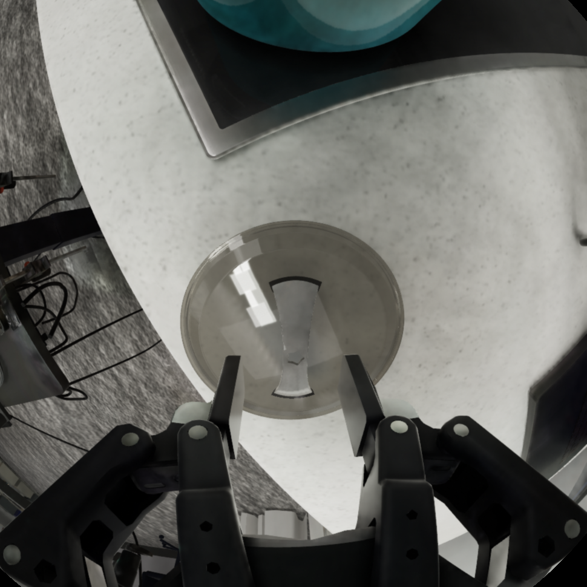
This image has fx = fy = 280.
Getting the fingertips onto pixel [515, 259] requires moving 13.5 centimeters to the right, 4.5 centimeters up and 2.5 centimeters forward.
In its own frame, the gripper should go toward pixel [514, 363] by 16.8 centimeters to the right and 3.2 centimeters down.
To center pixel [203, 63] on the tool axis, the gripper moves 3.9 centimeters to the left and 13.3 centimeters up.
